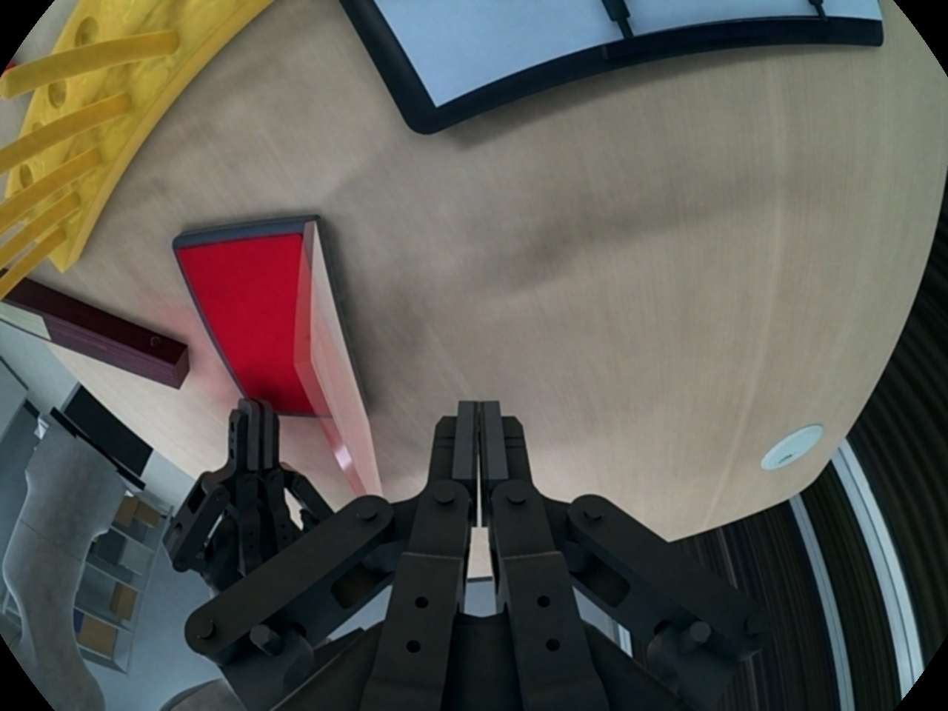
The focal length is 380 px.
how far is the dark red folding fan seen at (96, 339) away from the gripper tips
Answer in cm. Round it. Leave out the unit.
25
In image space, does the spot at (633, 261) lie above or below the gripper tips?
Above.
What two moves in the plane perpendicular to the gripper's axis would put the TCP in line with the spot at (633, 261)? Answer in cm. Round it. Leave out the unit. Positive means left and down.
(-7, -5)
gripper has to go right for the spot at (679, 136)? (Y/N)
Y.
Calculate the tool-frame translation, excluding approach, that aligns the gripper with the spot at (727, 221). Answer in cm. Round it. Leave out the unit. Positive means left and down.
(-11, -7)
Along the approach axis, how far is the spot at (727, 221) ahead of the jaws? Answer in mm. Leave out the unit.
49
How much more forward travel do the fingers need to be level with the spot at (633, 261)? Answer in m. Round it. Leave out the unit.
0.06
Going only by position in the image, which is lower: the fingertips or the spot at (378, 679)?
The spot at (378, 679).
